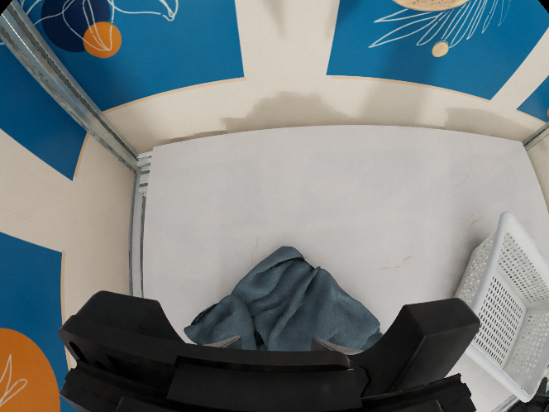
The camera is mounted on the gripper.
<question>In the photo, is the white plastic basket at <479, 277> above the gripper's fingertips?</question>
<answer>Yes</answer>
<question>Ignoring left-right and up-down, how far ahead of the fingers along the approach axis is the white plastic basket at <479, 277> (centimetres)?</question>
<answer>12.6 centimetres</answer>
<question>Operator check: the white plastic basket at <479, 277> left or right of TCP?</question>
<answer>Right</answer>
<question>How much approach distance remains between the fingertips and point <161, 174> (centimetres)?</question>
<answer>30.7 centimetres</answer>
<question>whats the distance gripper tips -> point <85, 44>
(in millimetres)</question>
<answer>417 millimetres</answer>
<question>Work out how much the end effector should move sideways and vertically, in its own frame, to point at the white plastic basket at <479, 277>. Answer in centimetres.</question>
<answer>Right: 33.2 centimetres, down: 6.0 centimetres</answer>
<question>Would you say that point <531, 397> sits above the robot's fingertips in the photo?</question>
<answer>No</answer>
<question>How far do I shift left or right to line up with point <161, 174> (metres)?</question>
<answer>Left: 0.223 metres</answer>
